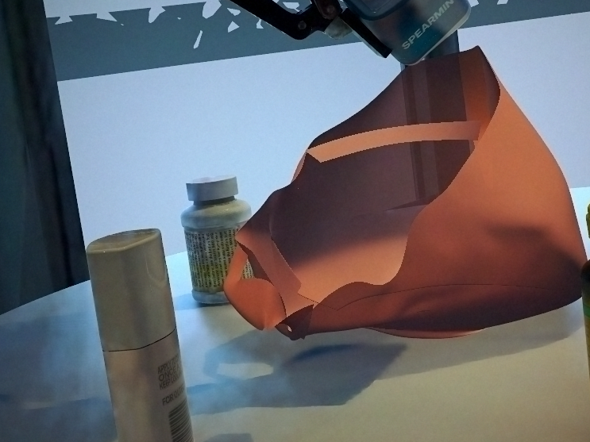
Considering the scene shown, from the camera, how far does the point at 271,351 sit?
2.317 ft

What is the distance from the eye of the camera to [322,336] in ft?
2.387

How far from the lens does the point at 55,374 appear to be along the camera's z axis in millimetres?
723

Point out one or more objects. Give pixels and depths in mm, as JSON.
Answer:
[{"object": "white container", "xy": [139, 410], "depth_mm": 467}, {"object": "orange hollow shell", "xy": [449, 258], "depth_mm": 623}]

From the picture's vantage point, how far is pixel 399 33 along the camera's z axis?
2.034 feet

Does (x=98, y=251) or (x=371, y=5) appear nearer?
(x=98, y=251)

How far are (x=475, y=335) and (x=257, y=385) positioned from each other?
14.1cm

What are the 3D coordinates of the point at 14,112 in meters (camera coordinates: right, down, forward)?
(-0.355, -0.138, 1.418)

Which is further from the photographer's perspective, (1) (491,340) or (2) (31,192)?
(2) (31,192)

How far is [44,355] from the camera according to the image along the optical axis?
0.775 m

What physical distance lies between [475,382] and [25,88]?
962 mm

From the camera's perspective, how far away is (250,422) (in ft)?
1.895

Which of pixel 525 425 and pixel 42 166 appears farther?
pixel 42 166

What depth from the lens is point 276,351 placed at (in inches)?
27.81

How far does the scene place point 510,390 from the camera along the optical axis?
22.48 inches

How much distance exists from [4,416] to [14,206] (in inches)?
33.60

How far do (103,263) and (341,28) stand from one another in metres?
0.241

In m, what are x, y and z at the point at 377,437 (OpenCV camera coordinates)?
(0.040, 0.104, 0.531)
